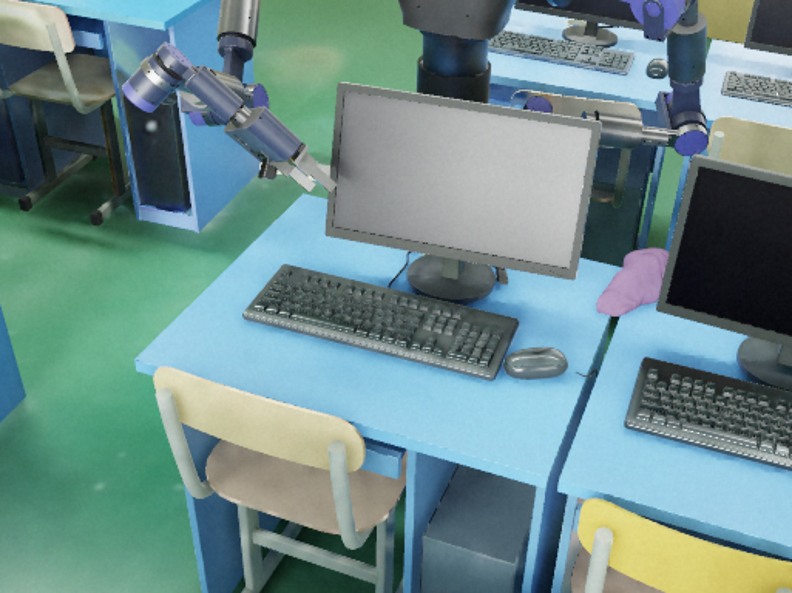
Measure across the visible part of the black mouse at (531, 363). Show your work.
True size: about 10.7 cm
Edges: (503, 363), (567, 363)
Apparent size = 567 - 503 = 64 px
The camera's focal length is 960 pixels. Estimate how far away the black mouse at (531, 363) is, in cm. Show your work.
Depth = focal length * true size / apparent size = 960 * 10.7 / 64 = 160.5 cm
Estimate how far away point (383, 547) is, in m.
1.854
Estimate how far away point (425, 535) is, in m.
1.705
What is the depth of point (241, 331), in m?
1.649
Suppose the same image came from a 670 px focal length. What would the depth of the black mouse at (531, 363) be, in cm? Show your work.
Depth = focal length * true size / apparent size = 670 * 10.7 / 64 = 112.0 cm
